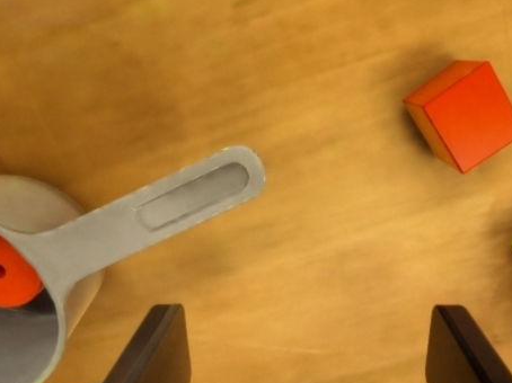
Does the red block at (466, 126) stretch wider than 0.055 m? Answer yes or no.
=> No
